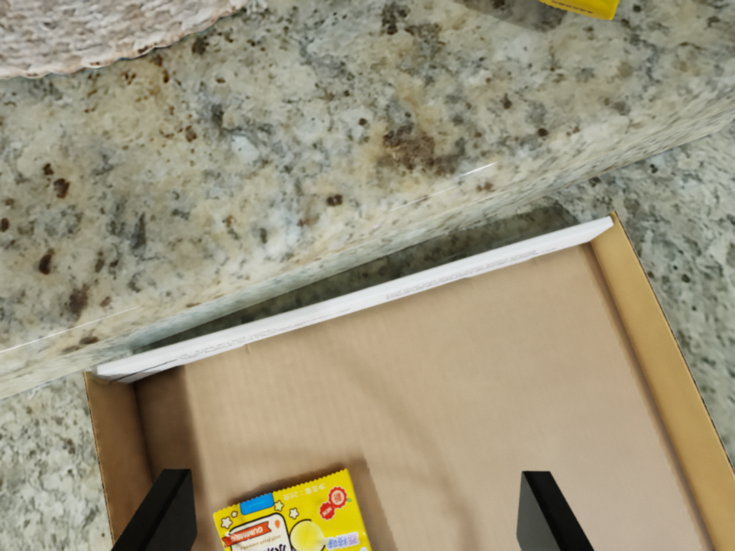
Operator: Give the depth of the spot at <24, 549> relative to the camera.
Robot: 30.8 cm
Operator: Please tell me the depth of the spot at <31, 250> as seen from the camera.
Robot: 21.9 cm
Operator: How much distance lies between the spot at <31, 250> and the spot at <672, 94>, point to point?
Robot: 29.2 cm
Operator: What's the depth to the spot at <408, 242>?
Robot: 31.5 cm
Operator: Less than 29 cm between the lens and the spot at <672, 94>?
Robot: Yes
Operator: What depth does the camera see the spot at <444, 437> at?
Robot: 30.2 cm
